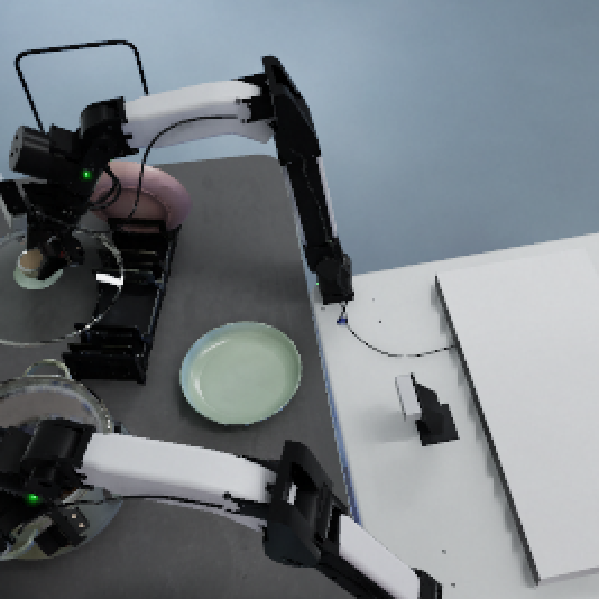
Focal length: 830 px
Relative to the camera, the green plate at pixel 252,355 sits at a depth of 1.40 m.
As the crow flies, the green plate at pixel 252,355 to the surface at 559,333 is 0.51 m.
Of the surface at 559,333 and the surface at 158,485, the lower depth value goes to the surface at 158,485.
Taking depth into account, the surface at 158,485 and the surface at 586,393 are 0.75 m apart.
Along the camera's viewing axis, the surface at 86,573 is 1.19 m out.
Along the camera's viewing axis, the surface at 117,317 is 1.46 m out.
